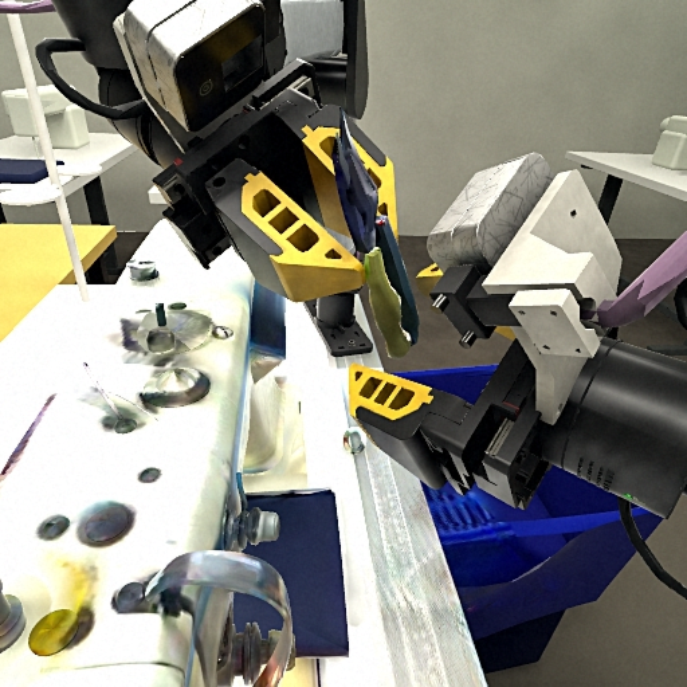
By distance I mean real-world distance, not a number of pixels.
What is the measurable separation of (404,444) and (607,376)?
7.8 centimetres

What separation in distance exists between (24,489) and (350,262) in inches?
6.37

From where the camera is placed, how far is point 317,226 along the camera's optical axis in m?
0.20

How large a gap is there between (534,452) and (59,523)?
18.5 centimetres

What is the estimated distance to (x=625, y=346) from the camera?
180 millimetres

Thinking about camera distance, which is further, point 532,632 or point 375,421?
point 532,632

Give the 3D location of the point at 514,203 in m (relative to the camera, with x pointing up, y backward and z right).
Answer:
(0.043, -0.144, 0.052)

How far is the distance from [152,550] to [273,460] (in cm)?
36.0

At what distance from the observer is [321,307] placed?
2.536ft

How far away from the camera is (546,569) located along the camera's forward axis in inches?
28.98

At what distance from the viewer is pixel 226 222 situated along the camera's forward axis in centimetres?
20.6

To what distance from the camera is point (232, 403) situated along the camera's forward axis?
25.5 centimetres

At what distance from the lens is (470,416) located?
0.17m

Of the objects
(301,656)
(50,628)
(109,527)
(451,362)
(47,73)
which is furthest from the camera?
(451,362)

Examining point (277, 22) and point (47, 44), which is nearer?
point (277, 22)

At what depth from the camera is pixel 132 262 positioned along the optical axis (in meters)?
0.36

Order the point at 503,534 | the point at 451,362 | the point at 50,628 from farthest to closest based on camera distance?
the point at 451,362, the point at 503,534, the point at 50,628

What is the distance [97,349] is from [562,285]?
256 millimetres

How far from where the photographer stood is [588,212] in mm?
150

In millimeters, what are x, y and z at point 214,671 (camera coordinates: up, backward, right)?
(-145, -207, -57)

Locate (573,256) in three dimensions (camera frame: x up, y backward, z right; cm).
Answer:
(2.1, -11.6, 5.7)

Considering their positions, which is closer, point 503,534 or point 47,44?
point 47,44

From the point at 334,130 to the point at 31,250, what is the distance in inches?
42.33
